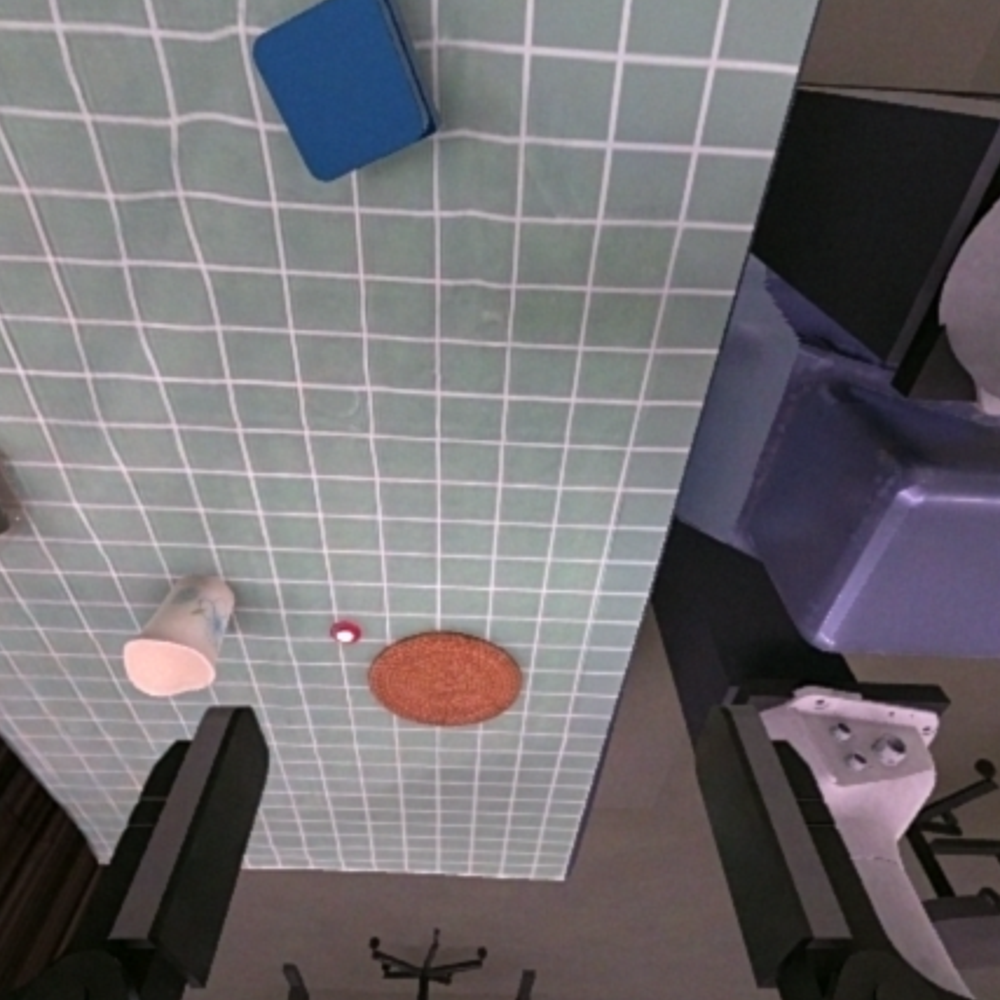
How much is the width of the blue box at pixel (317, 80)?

72 mm.

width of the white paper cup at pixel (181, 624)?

63 mm.

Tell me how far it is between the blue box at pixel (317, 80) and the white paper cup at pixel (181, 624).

391 mm.

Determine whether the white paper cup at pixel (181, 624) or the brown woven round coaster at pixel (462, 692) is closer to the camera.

The white paper cup.

